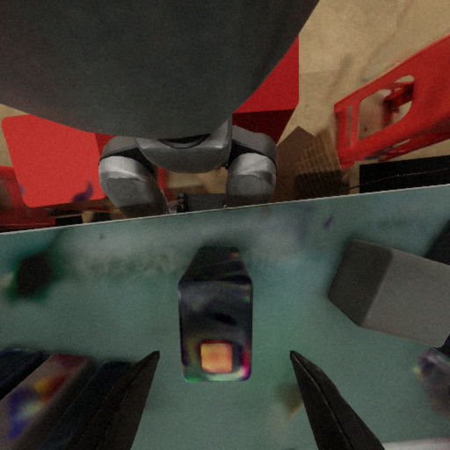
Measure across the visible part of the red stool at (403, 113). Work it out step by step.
Real span ≈ 37.8 cm
Edge pixels: (380, 74), (424, 147)
Span in the image = √((424 − 380)² + (147 − 74)²) = 85 px
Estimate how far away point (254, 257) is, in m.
0.203
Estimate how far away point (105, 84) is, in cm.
5.8
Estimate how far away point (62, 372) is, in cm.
19.4
